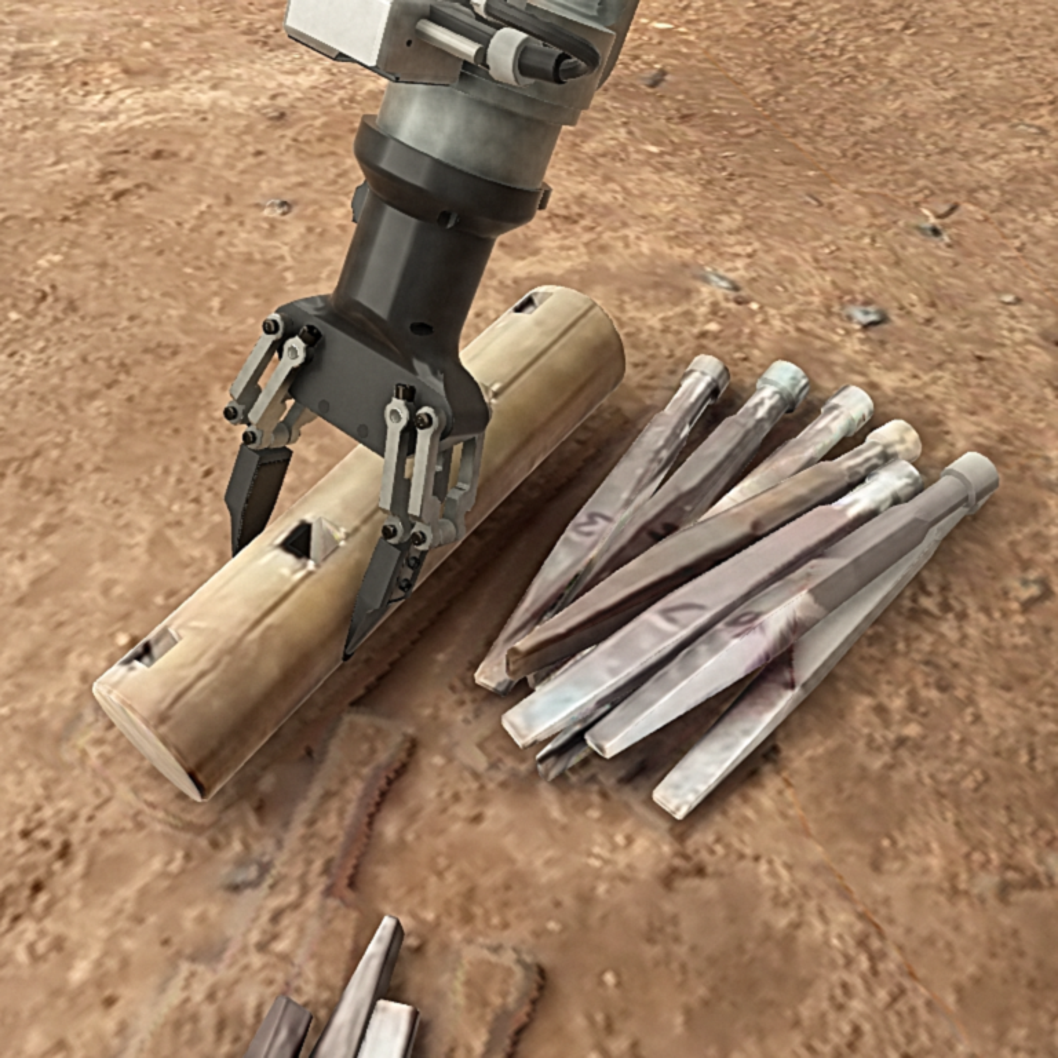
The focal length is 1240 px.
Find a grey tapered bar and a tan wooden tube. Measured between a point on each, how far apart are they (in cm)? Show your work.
Grey tapered bar: at (744, 649), depth ≈ 48.1 cm
Tan wooden tube: at (245, 656), depth ≈ 46.4 cm
Offset in the image plane ≈ 19.0 cm
Depth offset = 48.1 − 46.4 = 1.7 cm
Distance = √(offset in the image plane² + depth offset²) = √(19.0² + 1.7²) = 19.1 cm
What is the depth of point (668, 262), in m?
0.677
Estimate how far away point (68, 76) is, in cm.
88.8
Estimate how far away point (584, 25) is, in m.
0.396
